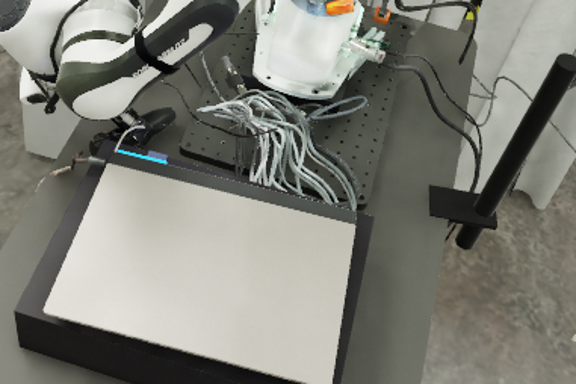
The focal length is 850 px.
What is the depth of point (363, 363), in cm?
112.6
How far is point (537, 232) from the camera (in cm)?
240.2
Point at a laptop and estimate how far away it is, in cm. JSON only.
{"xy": [245, 245], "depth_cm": 106.7}
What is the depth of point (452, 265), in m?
2.298
